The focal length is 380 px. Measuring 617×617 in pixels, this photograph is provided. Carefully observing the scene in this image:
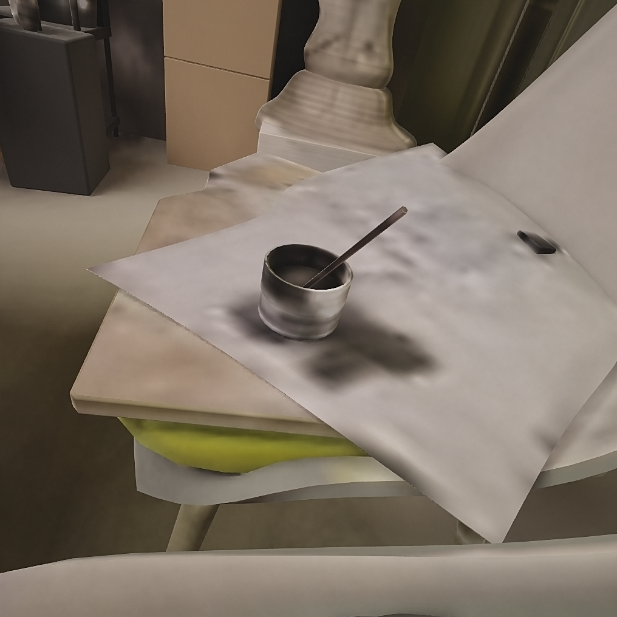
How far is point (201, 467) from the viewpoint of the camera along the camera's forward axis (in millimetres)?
230

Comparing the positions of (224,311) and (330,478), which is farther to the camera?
(224,311)

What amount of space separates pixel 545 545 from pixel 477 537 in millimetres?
341

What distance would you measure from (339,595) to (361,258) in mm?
277

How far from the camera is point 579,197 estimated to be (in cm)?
44.0

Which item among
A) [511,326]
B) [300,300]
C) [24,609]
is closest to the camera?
[24,609]

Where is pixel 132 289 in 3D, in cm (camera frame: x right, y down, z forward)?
(-12.4, -1.4, 26.9)

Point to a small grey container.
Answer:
(301, 280)

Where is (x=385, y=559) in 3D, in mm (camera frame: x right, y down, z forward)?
(34, 110, 167)

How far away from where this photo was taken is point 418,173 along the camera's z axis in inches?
21.71

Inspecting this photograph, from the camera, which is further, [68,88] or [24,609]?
[68,88]

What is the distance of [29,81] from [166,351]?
1.411m

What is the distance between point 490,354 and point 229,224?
0.272 metres

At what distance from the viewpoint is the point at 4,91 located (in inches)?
46.39

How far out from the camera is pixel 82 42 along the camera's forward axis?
1.242 meters

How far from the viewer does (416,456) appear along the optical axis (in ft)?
0.674

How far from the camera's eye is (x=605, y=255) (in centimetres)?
39.9

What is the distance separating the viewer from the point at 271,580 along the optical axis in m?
0.168
